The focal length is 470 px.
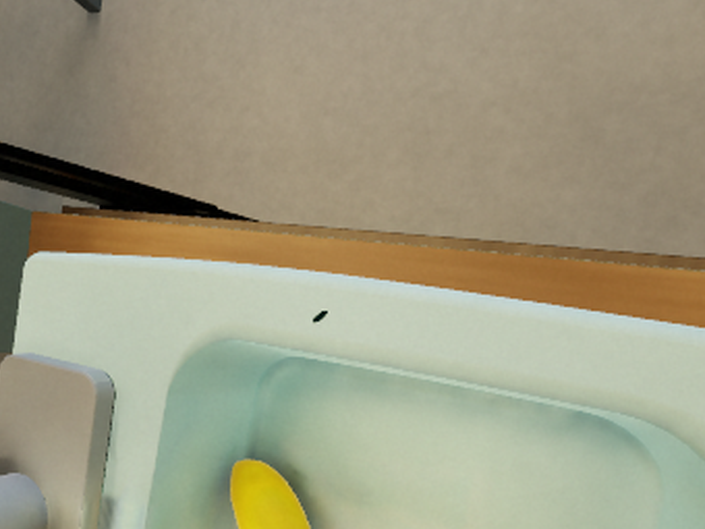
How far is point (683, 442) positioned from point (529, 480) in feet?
0.212

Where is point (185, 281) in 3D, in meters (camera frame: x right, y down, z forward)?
(-0.054, 0.008, 0.150)

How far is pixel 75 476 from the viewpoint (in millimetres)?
139

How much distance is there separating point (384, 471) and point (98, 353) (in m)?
0.115

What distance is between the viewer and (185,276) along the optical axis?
0.150 meters

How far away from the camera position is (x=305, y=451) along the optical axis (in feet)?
0.608

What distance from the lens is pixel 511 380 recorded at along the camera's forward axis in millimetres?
117

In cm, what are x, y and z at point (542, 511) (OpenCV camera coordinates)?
(6.7, 8.9, 15.6)

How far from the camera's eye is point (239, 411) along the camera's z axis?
183 mm

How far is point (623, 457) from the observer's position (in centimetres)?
15.4

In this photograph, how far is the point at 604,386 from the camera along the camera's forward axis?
0.362 ft

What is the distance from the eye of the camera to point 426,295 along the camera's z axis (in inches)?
5.01

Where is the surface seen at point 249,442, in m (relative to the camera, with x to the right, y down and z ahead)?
(-0.045, 0.080, 0.191)

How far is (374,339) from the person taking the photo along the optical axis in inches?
5.05

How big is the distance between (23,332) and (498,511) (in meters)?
0.188
